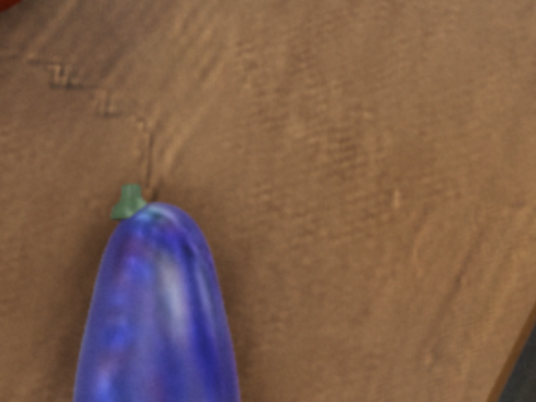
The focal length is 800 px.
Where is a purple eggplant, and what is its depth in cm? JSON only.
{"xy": [133, 346], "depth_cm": 17.6}
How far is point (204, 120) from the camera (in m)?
0.22
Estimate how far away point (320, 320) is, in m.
0.21
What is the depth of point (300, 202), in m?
0.22
